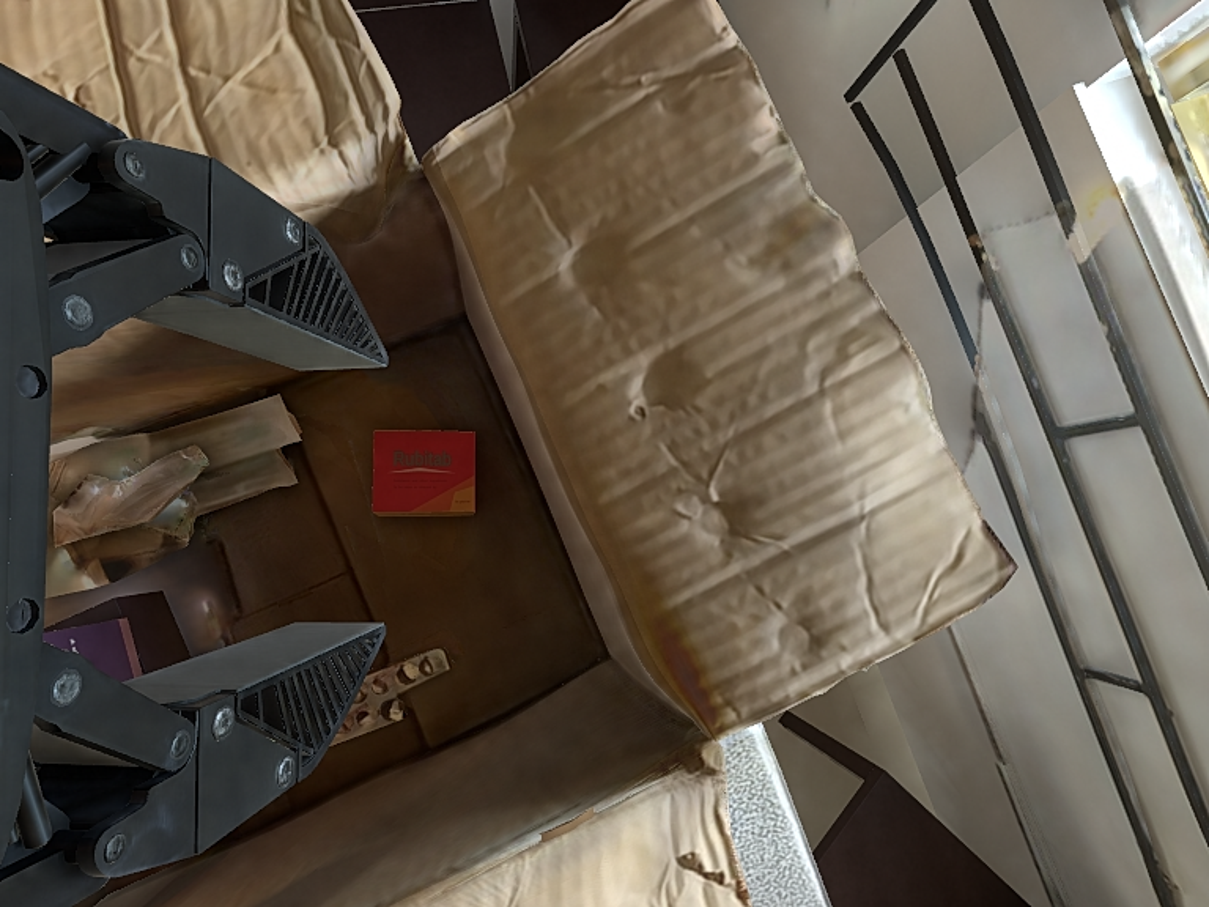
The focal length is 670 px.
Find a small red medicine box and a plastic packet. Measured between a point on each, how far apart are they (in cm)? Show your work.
Small red medicine box: at (433, 466), depth ≈ 44.6 cm
Plastic packet: at (107, 503), depth ≈ 42.3 cm
Offset across the image ≈ 20.0 cm
Depth offset = 44.6 - 42.3 = 2.3 cm
Distance = sqrt(offset across the image^2 + depth offset^2) = sqrt(20.0^2 + 2.3^2) = 20.1 cm
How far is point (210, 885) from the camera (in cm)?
35.6
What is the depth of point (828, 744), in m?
1.349
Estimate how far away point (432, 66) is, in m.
1.165
